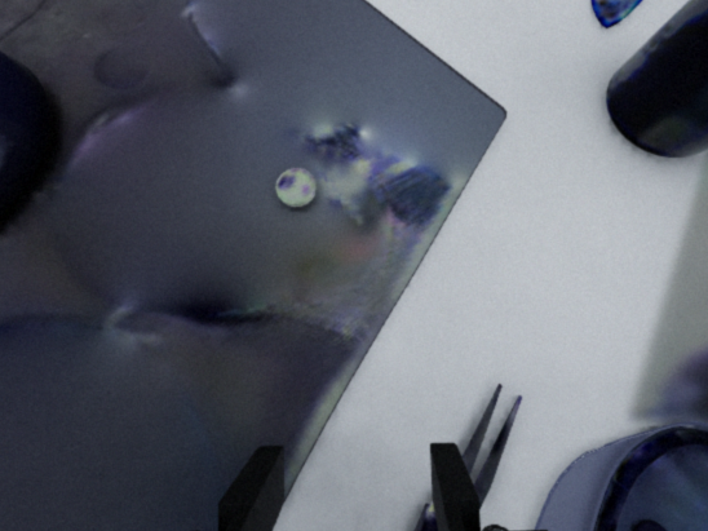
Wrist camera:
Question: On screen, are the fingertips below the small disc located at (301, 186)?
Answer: Yes

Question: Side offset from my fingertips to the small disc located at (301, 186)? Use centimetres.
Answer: Left: 4 cm

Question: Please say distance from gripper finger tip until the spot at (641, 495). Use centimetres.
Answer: 13 cm

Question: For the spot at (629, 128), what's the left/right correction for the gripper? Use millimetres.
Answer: Right: 141 mm

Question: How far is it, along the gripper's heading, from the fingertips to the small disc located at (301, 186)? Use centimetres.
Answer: 6 cm

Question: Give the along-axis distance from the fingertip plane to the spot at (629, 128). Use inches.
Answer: 3 in

